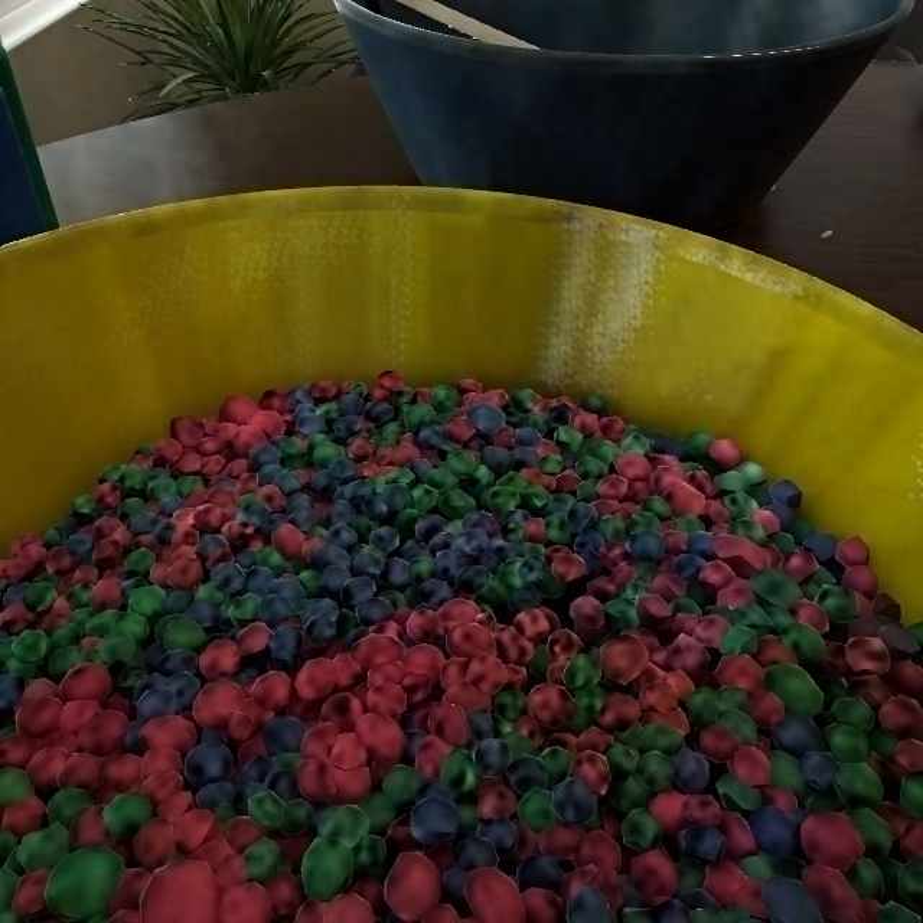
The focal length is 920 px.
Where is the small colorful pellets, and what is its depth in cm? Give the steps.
Pixel: (570, 769)
Endpoints: (448, 754), (690, 750)
Size in the image = sqrt((690 - 448)^2 + (754 - 750)^2) = 242 px
Physical size ≈ 2.9 cm
Depth = focal length * physical size / size in the image = 920 * 2.9 / 242 = 11.0 cm
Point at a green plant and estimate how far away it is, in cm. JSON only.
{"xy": [243, 69], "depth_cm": 125.4}
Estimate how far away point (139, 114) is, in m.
1.40
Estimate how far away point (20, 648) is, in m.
0.13
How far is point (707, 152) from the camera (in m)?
0.24
